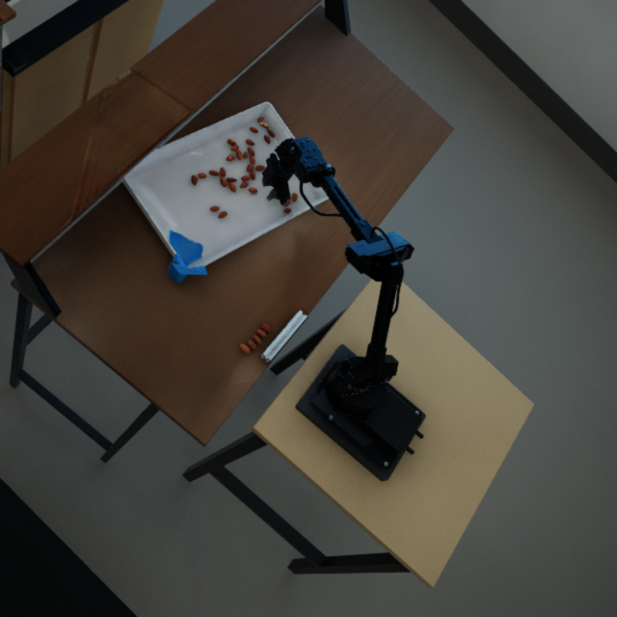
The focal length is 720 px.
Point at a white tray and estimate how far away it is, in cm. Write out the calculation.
Position in the image: (170, 176)
Opposite edges: (194, 132), (249, 241)
Apparent span = √((249 − 194)² + (241 − 132)²) = 122 px
Actual span ≈ 24.5 cm
Depth = focal length × actual span ÷ apparent span = 720 × 24.5 ÷ 122 = 144.6 cm
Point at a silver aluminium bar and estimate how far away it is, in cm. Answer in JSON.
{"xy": [278, 345], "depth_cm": 136.9}
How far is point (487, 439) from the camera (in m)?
1.542
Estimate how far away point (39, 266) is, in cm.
125.7
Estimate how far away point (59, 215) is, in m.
1.178
